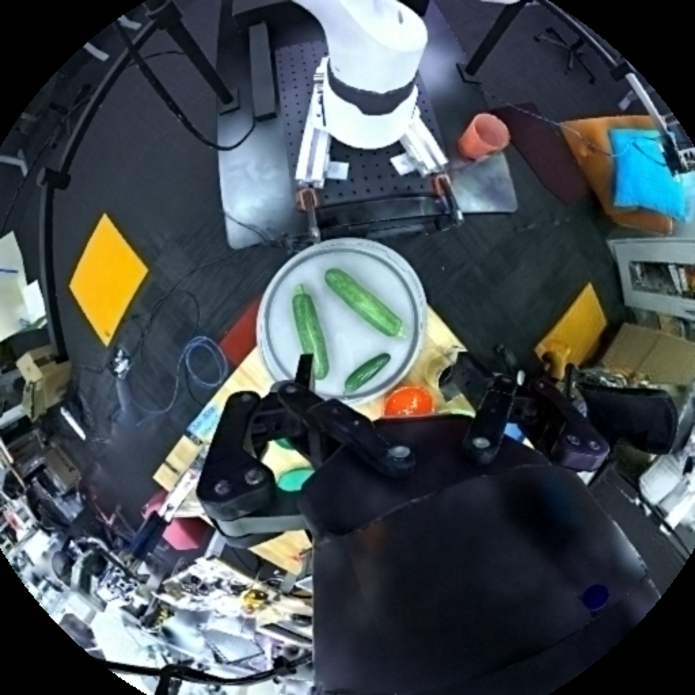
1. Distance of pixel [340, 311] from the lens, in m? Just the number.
0.538
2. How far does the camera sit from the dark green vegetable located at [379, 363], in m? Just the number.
0.538
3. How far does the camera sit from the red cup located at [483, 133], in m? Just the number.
0.391
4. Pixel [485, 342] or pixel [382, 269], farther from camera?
pixel [485, 342]
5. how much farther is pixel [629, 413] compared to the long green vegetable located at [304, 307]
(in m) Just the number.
0.129
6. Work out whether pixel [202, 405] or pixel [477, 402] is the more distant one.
pixel [202, 405]
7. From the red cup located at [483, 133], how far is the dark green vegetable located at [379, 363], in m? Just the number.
0.528
